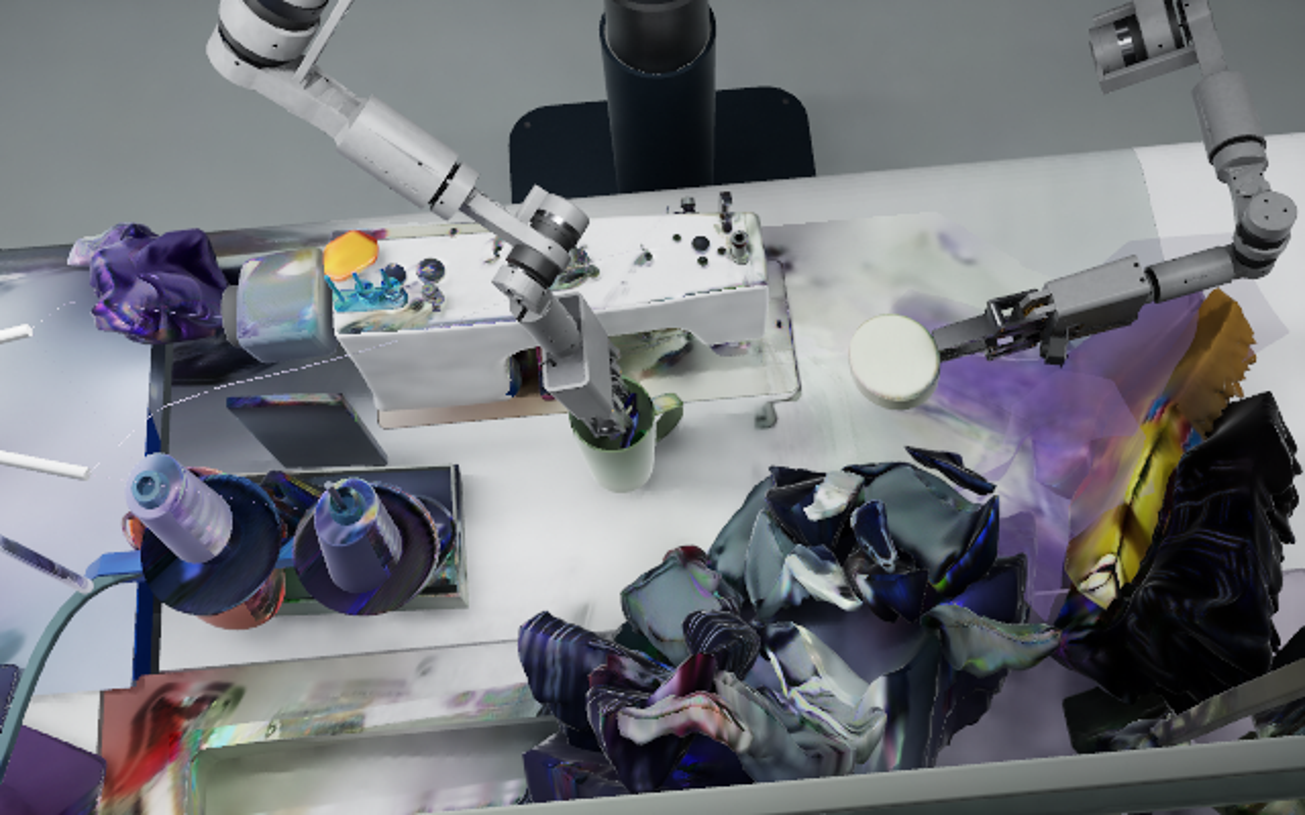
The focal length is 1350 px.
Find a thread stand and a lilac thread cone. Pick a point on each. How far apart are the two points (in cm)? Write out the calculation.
Thread stand: at (186, 593), depth ≈ 125.5 cm
Lilac thread cone: at (198, 514), depth ≈ 118.0 cm
Difference across the image ≈ 8.8 cm
Depth difference = 125.5 − 118.0 = 7.5 cm
Straight-line distance = √(difference across the image² + depth difference²) = √(8.8² + 7.5²) = 11.6 cm
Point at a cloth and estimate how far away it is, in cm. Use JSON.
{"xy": [1114, 551], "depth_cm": 140.4}
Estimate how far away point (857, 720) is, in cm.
124.2
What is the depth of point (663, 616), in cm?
133.3
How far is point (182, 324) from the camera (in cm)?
160.3
